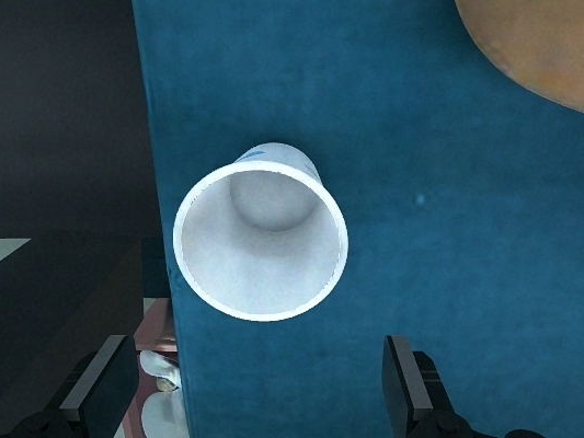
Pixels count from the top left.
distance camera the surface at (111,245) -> 0.656 meters
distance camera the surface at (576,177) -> 0.265 meters
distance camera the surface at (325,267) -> 0.210 meters
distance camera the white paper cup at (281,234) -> 0.274 meters
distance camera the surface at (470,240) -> 0.282 meters
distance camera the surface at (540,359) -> 0.311 meters
